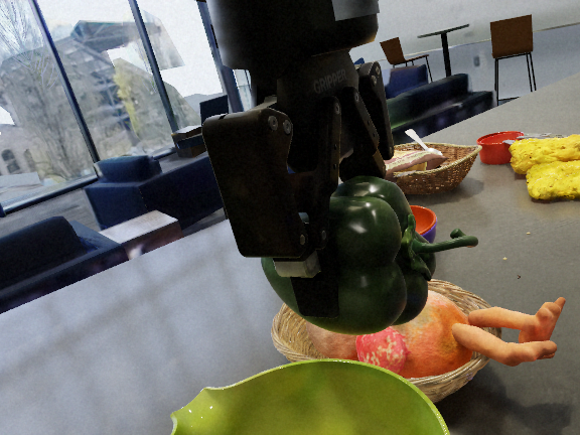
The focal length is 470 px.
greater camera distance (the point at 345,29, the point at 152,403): The point at 152,403
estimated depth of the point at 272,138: 6.7 in
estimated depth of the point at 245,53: 7.6 in
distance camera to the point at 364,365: 13.2 in
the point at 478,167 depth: 37.5 in
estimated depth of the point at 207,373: 21.0 in
